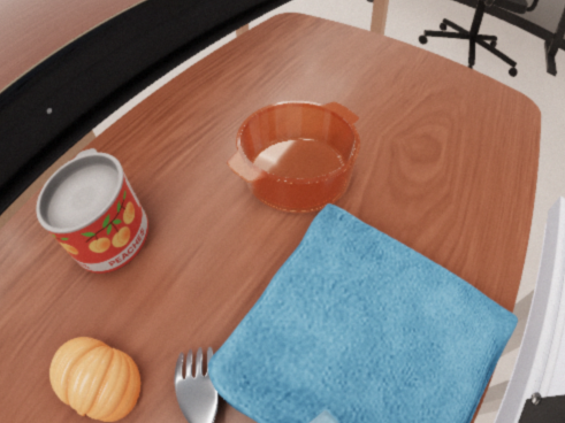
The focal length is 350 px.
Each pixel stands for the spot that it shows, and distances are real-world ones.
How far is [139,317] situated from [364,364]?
14.0 cm

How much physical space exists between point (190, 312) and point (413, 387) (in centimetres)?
14.0

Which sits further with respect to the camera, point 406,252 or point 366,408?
point 406,252

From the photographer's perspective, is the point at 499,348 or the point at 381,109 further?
the point at 381,109

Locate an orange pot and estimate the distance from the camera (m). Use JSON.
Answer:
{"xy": [317, 174], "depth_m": 0.272}

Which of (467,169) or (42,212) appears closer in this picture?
(42,212)

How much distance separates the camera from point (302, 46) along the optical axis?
0.403 meters

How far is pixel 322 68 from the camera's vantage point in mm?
370

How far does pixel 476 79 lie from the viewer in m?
0.371

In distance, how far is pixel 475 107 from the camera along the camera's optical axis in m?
0.335

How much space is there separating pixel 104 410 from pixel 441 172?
11.64 inches

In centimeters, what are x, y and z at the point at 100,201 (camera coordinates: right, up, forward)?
(-11.4, 0.8, 20.3)

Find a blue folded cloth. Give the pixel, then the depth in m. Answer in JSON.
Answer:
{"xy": [352, 360], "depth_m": 0.178}

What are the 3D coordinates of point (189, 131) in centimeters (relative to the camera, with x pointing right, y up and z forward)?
(-8.4, 7.4, 31.0)

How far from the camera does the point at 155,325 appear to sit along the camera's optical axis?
0.203 m

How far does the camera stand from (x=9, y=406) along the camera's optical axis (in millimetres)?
162

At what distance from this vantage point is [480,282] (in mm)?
217

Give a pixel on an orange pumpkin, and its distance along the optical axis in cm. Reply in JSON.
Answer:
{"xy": [77, 376], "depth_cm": 15.3}

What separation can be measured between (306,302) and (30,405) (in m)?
0.195

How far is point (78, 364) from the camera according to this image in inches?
6.19
